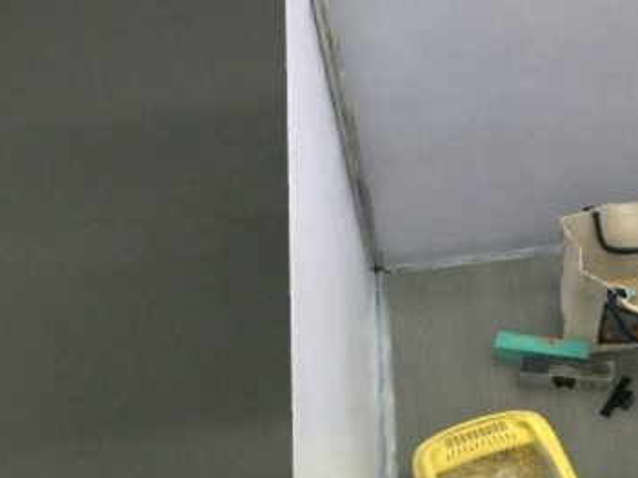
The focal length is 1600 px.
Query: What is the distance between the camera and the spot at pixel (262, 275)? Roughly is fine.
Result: The depth is 4.5 m.
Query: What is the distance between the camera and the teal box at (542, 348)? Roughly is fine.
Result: The depth is 3.2 m.
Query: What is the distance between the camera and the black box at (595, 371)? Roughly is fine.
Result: The depth is 3.2 m.
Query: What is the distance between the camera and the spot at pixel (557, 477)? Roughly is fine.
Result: The depth is 3.0 m.
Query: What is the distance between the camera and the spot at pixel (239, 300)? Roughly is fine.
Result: The depth is 4.5 m.
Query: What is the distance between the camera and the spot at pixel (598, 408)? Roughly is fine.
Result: The depth is 3.2 m.
